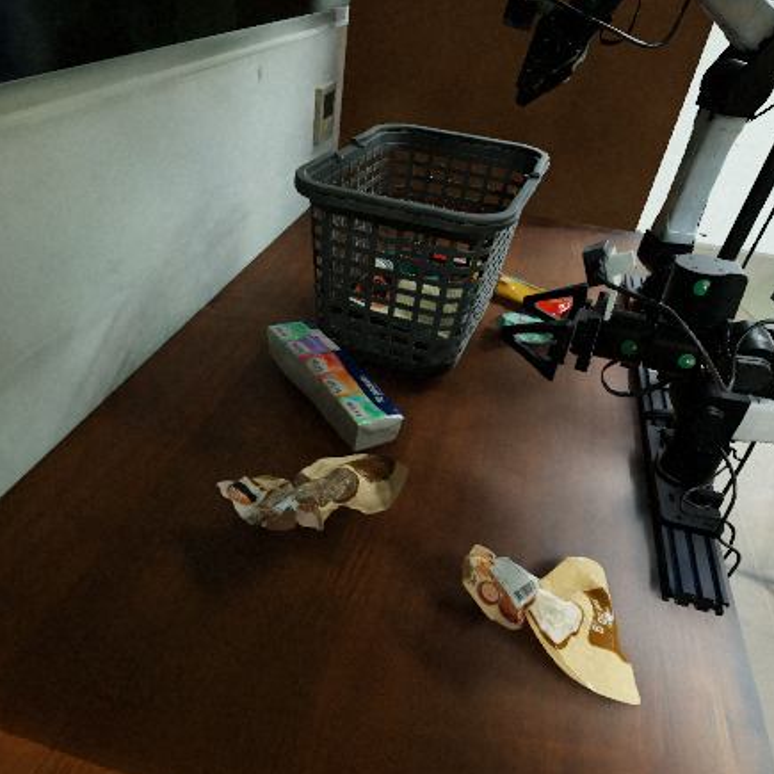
<question>How much is the width of the tissue pack at (x=353, y=419)? Tell me briefly.</question>
<answer>The real width of the tissue pack at (x=353, y=419) is roughly 8.0 cm.</answer>
